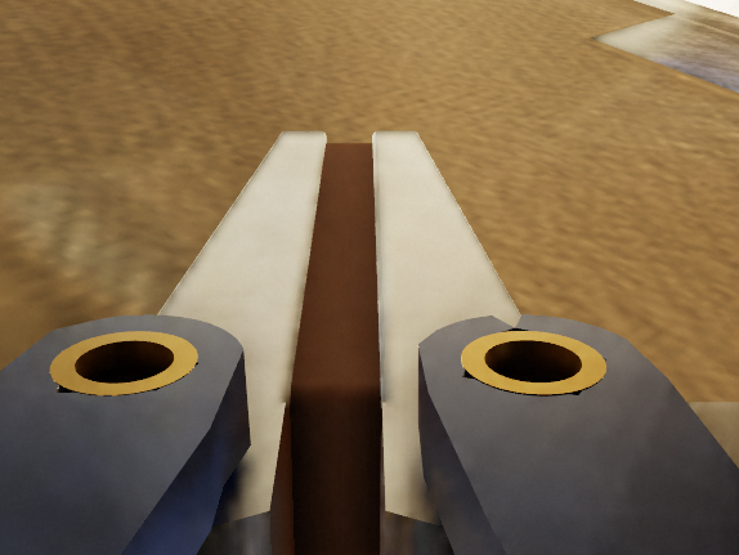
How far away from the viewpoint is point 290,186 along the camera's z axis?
8.3cm

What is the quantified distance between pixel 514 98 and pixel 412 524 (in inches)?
7.20

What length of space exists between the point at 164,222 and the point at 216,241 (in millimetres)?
75

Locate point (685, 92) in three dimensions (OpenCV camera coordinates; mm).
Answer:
(71, -42, 229)

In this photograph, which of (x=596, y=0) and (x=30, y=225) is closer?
(x=30, y=225)

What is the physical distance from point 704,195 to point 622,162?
0.66 inches

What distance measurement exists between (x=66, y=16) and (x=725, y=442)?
7.94 inches

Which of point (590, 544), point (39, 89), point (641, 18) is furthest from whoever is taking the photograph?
point (641, 18)

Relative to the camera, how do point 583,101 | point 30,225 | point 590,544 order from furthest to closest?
point 583,101 → point 30,225 → point 590,544

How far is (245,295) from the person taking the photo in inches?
2.40

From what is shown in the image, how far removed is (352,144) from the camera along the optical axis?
99 millimetres

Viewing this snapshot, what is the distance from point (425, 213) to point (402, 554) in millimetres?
39

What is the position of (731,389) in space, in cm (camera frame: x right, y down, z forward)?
(4.6, 1.4, 12.8)

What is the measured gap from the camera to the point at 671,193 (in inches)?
7.23

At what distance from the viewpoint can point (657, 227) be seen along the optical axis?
17.0 centimetres

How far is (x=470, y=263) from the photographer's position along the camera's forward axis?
2.60 inches

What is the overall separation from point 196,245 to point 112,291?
0.055ft

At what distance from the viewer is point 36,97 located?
17.8cm

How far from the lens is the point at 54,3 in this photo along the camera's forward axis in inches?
8.86

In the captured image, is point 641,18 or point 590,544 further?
point 641,18

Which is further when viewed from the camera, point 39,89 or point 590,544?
point 39,89

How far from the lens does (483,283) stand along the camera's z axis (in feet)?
0.206

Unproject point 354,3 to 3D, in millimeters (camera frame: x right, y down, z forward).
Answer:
(-4, -69, 256)
